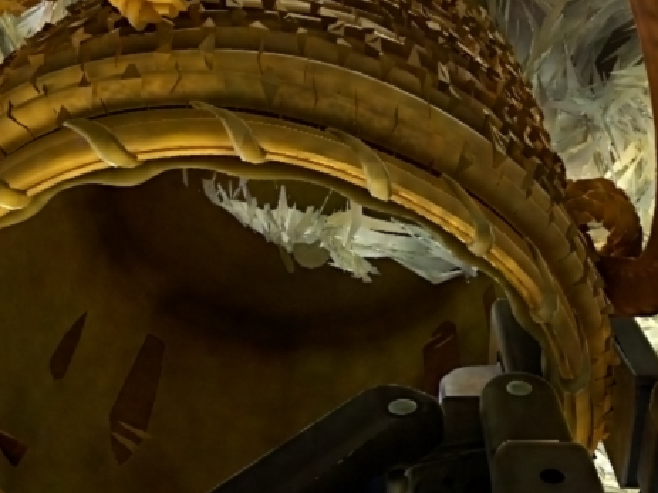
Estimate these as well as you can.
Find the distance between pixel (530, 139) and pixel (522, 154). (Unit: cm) About 1.0cm
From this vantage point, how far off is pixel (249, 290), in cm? About 24.6cm
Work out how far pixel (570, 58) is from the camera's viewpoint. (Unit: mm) About 208mm
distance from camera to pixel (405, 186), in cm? About 10.9cm
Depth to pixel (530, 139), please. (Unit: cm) About 13.7cm
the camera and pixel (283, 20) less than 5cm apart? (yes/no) No
